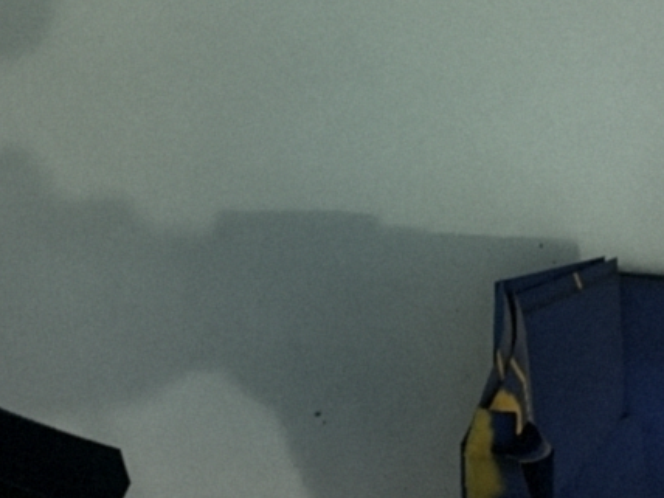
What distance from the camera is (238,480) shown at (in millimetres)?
217

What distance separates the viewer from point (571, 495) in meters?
0.227

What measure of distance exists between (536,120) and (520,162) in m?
0.025

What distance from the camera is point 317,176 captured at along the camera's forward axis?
24.5 centimetres

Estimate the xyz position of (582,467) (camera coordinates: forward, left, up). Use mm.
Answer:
(232, -93, -91)

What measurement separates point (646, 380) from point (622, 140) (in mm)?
124

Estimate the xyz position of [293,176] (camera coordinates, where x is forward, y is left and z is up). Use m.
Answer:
(0.242, 0.015, 0.027)

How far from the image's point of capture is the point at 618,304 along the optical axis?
252 millimetres

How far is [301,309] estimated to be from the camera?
0.235 m

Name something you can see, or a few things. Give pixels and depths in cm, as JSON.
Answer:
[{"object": "folded navy blue cloth", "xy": [653, 371], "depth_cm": 26.3}]

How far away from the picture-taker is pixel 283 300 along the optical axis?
23.4cm

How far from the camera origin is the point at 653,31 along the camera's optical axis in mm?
321

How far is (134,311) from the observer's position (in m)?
0.217

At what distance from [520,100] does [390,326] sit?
0.124 metres
